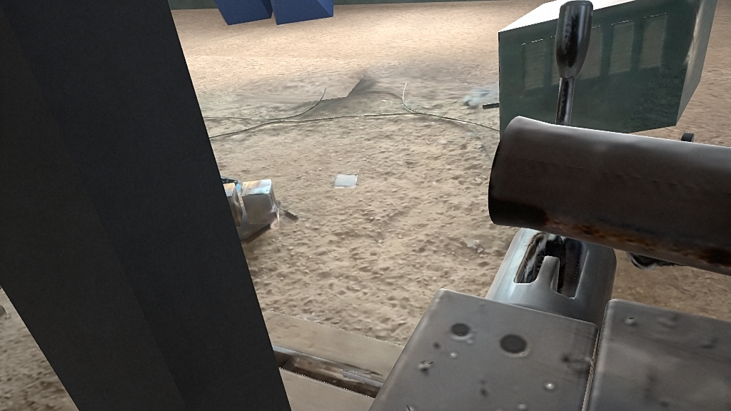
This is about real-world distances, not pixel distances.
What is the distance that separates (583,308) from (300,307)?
1194mm

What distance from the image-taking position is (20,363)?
133.5 cm

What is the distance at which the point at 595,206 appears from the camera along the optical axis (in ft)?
0.360

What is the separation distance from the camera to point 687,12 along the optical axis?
1.280m

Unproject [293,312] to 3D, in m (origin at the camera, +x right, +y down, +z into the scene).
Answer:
(-0.190, 0.284, 1.386)

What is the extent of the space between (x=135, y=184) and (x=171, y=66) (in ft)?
0.333

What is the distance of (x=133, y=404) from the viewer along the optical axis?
1.579 feet

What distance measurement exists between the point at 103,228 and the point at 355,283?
112.1cm

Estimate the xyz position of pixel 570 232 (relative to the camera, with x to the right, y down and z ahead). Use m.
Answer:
(0.046, 0.006, 0.118)

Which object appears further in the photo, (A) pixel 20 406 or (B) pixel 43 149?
(A) pixel 20 406

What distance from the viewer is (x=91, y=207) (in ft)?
1.153

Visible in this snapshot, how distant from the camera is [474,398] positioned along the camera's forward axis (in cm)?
21.5

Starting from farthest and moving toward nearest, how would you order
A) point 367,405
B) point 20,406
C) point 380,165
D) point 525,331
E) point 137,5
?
1. point 380,165
2. point 20,406
3. point 367,405
4. point 137,5
5. point 525,331

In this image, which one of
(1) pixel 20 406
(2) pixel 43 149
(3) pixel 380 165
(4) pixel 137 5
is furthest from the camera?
(3) pixel 380 165

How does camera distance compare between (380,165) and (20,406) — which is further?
(380,165)

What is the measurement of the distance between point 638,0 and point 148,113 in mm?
1344

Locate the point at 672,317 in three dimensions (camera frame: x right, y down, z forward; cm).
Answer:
(12.6, 4.6, 21.6)

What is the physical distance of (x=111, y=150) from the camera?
14.29 inches

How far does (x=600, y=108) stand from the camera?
1518 mm

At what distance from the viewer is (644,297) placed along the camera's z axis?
1.274m

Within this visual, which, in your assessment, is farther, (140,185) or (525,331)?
(140,185)

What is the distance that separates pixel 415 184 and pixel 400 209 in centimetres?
16.6
